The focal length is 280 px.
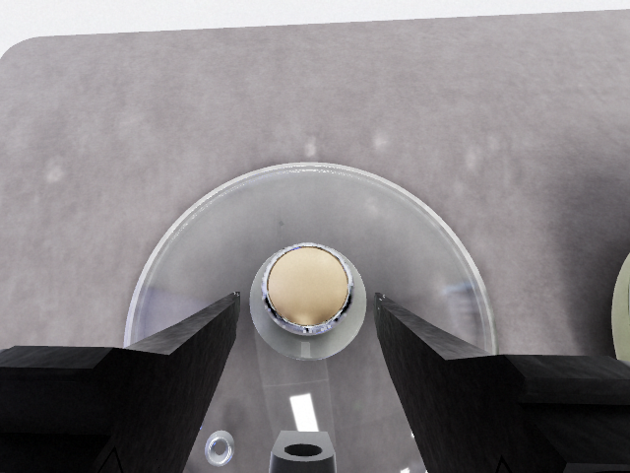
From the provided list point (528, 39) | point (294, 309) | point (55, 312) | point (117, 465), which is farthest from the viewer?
point (528, 39)

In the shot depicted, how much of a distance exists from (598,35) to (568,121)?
0.510ft

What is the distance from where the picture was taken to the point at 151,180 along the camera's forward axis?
9.17 inches

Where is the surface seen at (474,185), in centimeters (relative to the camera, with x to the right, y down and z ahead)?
(13.1, -4.2, 23.8)

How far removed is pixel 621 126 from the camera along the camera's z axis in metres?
0.270

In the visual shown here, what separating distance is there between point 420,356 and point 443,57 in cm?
33.8

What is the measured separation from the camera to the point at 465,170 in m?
0.244

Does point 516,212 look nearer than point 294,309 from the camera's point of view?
No

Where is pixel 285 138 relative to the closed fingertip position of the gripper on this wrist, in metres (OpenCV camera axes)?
(-0.023, -0.124, 0.123)

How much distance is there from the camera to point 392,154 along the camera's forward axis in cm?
25.1

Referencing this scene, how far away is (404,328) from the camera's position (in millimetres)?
100

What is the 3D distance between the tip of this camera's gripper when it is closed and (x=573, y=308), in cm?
18.8

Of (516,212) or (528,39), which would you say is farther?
(528,39)

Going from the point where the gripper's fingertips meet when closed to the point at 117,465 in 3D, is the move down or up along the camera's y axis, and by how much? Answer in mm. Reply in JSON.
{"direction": "down", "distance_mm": 17}

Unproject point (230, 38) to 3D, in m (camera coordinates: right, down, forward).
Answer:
(-0.101, -0.233, 0.322)

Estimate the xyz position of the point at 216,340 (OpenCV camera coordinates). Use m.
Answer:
(-0.038, 0.039, 0.103)

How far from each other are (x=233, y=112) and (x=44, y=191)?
7.05 inches

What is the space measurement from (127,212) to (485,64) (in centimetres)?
38.3

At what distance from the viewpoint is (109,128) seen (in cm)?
25.8

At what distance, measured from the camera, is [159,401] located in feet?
0.238

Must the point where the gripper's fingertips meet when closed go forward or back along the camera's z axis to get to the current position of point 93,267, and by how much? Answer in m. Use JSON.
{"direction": "forward", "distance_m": 0.064}

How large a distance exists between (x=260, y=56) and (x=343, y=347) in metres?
0.315

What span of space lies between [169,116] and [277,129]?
0.357 feet

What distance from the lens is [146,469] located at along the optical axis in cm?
6.8

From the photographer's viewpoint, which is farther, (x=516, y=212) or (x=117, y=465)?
(x=516, y=212)

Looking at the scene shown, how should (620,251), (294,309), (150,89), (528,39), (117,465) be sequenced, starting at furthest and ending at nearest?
(528,39) > (150,89) > (620,251) > (294,309) > (117,465)

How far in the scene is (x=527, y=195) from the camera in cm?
23.5
